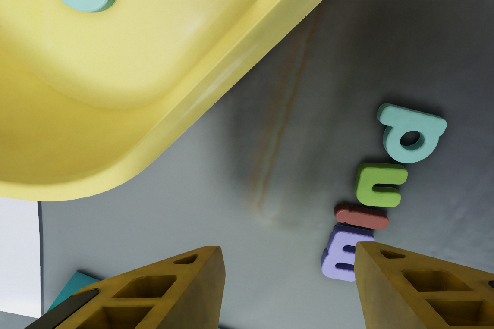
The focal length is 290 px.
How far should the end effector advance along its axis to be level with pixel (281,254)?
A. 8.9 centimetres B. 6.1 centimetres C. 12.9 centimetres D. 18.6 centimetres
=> B. 6.1 centimetres
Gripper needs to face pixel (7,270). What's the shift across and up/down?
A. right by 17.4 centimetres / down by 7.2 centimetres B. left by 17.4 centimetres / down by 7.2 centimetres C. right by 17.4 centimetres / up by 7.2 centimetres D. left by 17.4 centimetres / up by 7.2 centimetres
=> B. left by 17.4 centimetres / down by 7.2 centimetres
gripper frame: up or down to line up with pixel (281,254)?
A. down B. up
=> A. down
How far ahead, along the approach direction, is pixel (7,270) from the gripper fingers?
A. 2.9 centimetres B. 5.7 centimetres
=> B. 5.7 centimetres
